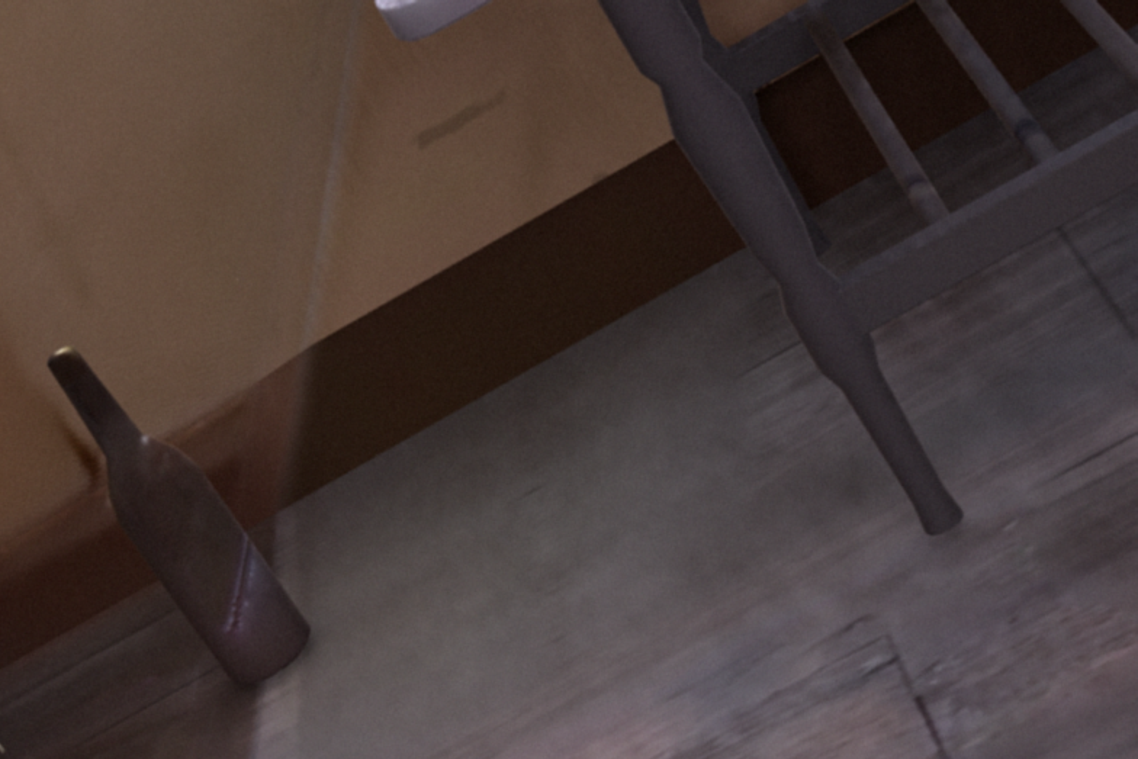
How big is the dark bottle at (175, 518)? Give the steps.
Actual span ≈ 25.8 cm
Opposite edges: (57, 349), (281, 670)
Apparent span = √((281 - 57)² + (670 - 349)²) = 391 px
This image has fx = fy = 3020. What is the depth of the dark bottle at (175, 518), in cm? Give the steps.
Distance from the camera = focal length · actual span / apparent span = 3020 · 25.8 / 391 = 199.3 cm
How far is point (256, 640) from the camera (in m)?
1.961
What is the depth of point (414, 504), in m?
2.081
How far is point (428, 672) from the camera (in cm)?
185.6
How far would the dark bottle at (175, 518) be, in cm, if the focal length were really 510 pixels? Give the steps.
Distance from the camera = focal length · actual span / apparent span = 510 · 25.8 / 391 = 33.7 cm
